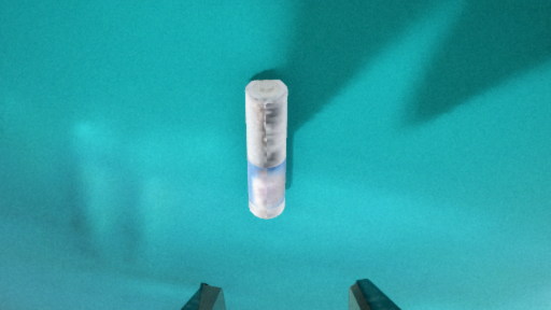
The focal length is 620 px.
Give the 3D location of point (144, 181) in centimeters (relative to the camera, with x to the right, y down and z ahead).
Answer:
(-3.7, 0.8, 17.6)

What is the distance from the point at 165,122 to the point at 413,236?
0.092 m

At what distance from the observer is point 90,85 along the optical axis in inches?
5.91

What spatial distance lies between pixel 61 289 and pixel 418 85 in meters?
0.140

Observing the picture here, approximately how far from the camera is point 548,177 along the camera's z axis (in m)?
0.184

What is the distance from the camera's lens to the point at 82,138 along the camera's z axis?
0.163m

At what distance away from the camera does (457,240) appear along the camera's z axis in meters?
0.206

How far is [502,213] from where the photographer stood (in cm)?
19.6

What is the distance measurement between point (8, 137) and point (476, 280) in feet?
0.537

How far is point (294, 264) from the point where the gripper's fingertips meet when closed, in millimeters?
72

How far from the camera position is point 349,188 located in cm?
18.4

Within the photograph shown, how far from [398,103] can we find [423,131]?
1.3 centimetres

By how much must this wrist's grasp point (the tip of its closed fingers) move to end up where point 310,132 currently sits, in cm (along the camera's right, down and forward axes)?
(0.8, -3.4, 2.6)

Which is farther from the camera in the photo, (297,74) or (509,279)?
(509,279)

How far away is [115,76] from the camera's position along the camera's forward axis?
5.85 inches

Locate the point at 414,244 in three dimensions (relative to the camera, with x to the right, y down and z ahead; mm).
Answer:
(47, 30, 206)

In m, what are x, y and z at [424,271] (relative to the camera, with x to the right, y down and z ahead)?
(0.053, 0.041, 0.219)

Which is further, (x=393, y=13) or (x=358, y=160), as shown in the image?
(x=358, y=160)

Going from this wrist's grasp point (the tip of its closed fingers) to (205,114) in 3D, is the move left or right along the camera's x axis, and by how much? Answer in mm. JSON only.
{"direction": "left", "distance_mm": 20}

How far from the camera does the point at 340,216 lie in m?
0.193

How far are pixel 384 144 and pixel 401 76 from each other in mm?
24

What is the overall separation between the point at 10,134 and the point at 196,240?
66mm

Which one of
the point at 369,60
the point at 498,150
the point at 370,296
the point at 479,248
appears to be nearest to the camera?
the point at 370,296

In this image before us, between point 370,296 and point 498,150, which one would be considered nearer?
point 370,296

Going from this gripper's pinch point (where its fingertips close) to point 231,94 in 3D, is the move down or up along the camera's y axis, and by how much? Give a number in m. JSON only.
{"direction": "up", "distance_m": 0.043}

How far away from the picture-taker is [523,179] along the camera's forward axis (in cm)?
18.4

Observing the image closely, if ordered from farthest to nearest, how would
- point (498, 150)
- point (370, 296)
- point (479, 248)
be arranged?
point (479, 248) → point (498, 150) → point (370, 296)
